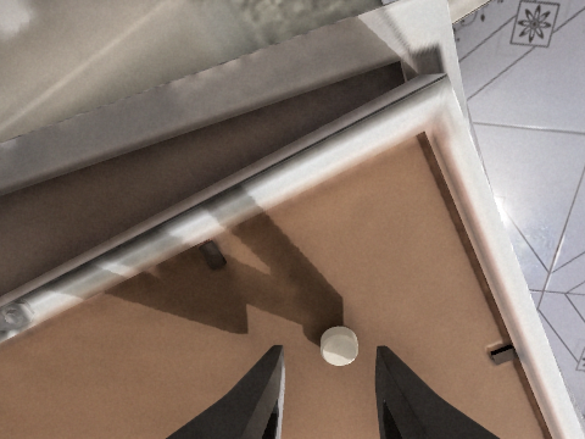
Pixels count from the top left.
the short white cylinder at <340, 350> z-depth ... 0.113 meters.
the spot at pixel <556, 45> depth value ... 0.831 meters.
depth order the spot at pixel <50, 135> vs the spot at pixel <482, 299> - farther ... The spot at pixel <50, 135>.
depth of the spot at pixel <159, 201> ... 0.140 meters.
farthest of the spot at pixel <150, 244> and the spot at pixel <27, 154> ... The spot at pixel <27, 154>.
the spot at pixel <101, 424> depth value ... 0.140 meters.
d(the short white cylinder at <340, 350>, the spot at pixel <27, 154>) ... 0.122 meters.
